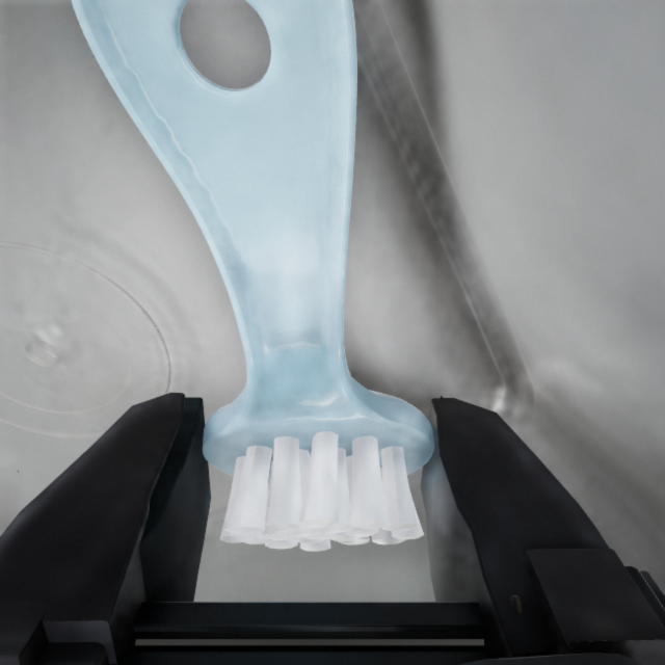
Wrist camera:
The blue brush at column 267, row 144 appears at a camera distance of 64 millimeters.
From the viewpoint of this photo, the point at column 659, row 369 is 60 millimeters away.
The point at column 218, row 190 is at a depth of 69 millimeters.
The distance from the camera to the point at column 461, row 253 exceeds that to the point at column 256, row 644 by 39 millimeters.
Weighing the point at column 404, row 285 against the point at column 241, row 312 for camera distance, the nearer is the point at column 241, row 312.
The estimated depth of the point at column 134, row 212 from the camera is 97 millimeters.
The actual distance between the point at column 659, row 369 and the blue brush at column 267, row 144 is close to 53 millimeters.
